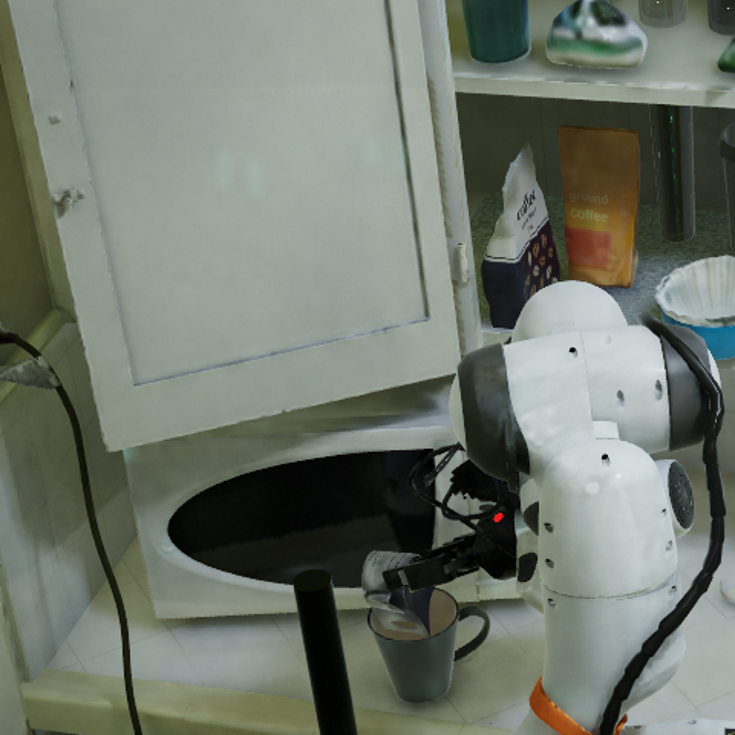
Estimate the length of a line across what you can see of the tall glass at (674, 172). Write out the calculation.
Actual size ~ 4.2 cm
Edge pixels: (655, 174), (693, 172)
Size in the image = sqrt((693 - 655)**2 + (174 - 172)**2) = 38 px
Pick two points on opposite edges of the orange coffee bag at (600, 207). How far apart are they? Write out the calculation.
Actual size ~ 8.0 cm
Edge pixels: (565, 207), (638, 207)
Size in the image = 638 - 565 = 73 px
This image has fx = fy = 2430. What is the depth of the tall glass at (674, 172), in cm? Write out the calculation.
Distance = focal length * actual size / size in the image = 2430 * 4.2 / 38 = 268.6 cm
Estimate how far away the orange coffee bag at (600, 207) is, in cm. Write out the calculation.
Distance = focal length * actual size / size in the image = 2430 * 8.0 / 73 = 266.3 cm
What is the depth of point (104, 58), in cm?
230.1
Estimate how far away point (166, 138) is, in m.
2.359
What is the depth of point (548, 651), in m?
1.934
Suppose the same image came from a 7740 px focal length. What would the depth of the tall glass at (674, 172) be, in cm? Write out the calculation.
Distance = focal length * actual size / size in the image = 7740 * 4.2 / 38 = 855.5 cm
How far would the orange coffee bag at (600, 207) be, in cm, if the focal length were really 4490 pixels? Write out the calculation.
Distance = focal length * actual size / size in the image = 4490 * 8.0 / 73 = 492.1 cm
